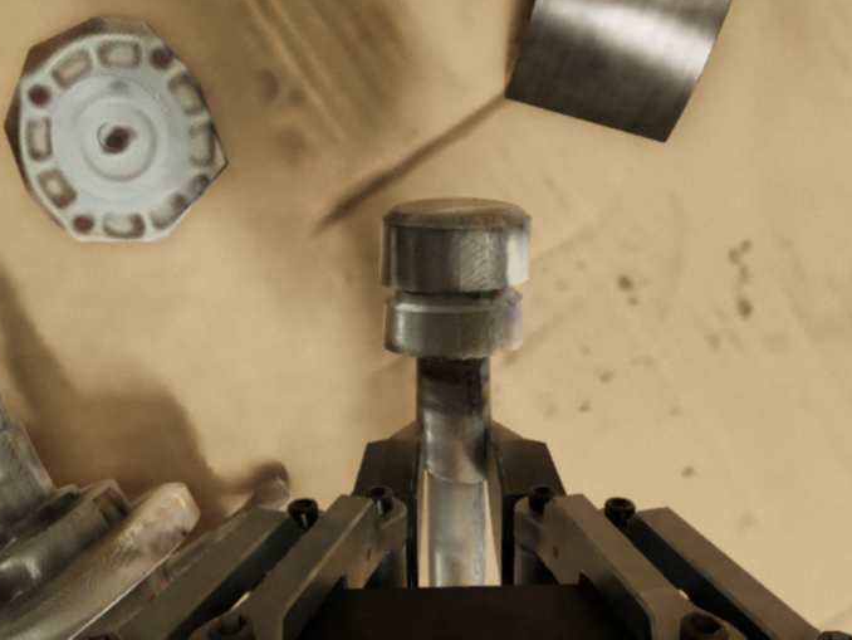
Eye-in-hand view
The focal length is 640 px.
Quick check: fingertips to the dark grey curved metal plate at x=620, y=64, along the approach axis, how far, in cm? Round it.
6
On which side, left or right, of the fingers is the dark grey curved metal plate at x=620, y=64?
right
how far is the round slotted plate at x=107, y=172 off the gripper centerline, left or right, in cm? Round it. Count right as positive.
-13
